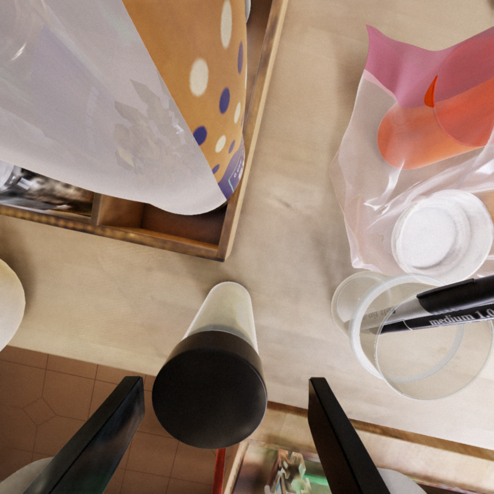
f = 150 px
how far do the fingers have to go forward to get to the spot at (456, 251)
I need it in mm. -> around 91 millimeters
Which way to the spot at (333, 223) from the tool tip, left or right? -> right
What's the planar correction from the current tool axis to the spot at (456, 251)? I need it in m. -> 0.237 meters to the right, 0.055 meters up
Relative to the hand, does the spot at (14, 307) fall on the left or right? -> left
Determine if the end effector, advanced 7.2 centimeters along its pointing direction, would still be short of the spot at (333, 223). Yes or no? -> yes
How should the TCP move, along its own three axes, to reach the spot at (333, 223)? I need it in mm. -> 104 millimeters to the right, 86 millimeters up, 95 millimeters forward
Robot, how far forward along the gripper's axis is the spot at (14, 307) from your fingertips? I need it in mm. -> around 59 millimeters
